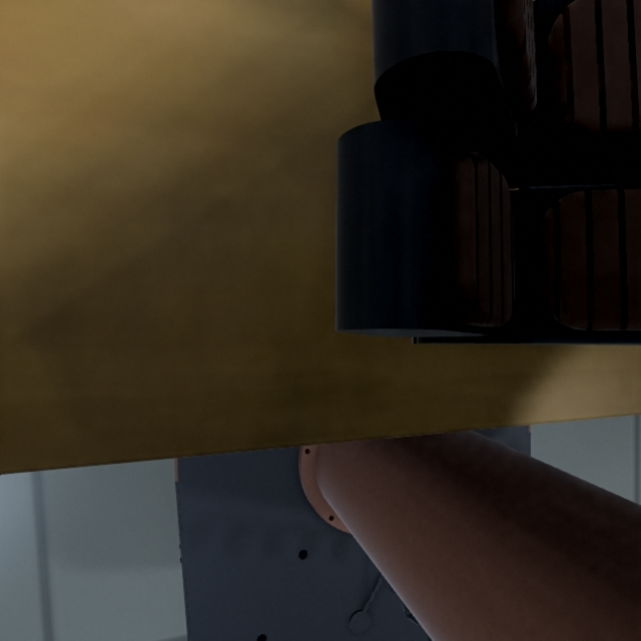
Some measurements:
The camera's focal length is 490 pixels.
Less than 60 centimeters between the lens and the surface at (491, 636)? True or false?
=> true
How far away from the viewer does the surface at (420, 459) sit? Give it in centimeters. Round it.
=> around 40 centimeters
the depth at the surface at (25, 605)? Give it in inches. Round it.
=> around 30 inches
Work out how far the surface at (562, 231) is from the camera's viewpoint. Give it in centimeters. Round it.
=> around 6 centimeters
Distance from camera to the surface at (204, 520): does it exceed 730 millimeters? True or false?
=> false
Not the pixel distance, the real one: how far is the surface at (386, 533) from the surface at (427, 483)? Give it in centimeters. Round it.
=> around 6 centimeters
